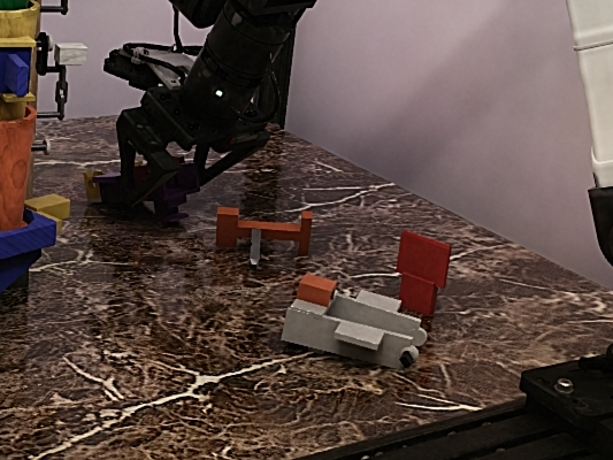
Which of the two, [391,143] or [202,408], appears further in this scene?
[391,143]

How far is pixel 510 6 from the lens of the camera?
4.328 feet

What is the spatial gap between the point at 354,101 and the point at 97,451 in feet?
2.60

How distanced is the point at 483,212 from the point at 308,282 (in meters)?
0.44

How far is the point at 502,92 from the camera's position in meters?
1.34

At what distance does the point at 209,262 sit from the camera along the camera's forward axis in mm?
1122

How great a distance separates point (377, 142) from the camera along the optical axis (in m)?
1.51

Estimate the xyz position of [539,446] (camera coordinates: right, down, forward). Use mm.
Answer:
(153, 142, 886)

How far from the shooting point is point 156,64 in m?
1.14

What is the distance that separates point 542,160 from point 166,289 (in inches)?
17.09

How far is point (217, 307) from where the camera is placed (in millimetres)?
1037

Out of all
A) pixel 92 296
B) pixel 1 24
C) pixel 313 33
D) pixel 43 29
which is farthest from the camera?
pixel 313 33

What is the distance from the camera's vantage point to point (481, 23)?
1354mm

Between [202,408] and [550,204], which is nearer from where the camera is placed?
[202,408]

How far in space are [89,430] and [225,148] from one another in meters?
0.37

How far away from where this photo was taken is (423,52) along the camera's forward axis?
142.9 cm

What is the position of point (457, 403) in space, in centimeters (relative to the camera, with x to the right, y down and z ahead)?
(10.4, 11.9, 93.1)
